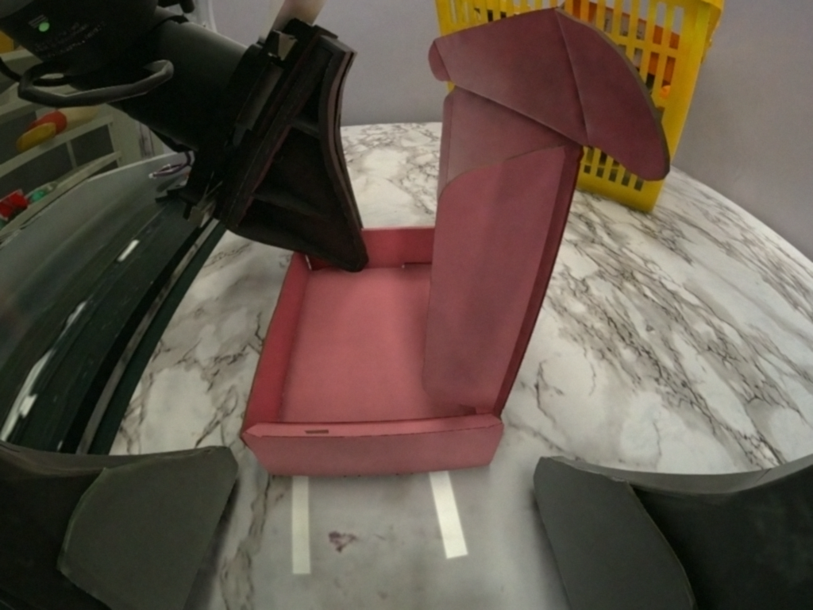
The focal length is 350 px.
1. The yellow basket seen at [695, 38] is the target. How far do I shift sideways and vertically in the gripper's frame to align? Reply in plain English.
Move the gripper 247 mm to the right and 203 mm up.
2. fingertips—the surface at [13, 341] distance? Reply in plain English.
About 311 mm.
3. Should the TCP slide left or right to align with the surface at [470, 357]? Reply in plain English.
Confirmed: right.
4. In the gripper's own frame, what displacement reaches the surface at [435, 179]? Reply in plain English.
In the tool frame, the offset from the fingertips to the surface at [435, 179] is 37 mm to the right, 37 mm up and 300 mm forward.
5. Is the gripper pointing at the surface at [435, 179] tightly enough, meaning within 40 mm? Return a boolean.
false
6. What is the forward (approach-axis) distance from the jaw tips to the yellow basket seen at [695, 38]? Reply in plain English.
177 mm.
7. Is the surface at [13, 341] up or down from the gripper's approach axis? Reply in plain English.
In the end effector's frame, pointing straight at the surface at [13, 341] requires the gripper to move down.
